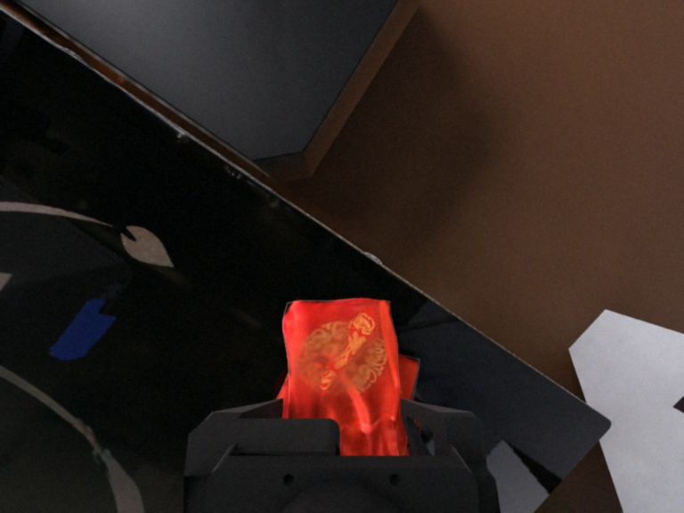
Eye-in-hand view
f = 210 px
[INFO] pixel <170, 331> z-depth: 0.194 metres
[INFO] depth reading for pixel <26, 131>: 0.159 metres
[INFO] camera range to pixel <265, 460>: 0.083 metres
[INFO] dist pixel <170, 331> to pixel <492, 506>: 0.252 metres
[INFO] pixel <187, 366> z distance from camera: 0.201 metres
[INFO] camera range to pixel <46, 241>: 0.173 metres
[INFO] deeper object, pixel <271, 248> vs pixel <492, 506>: pixel <271, 248>
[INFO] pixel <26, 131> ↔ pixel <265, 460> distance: 0.283 metres
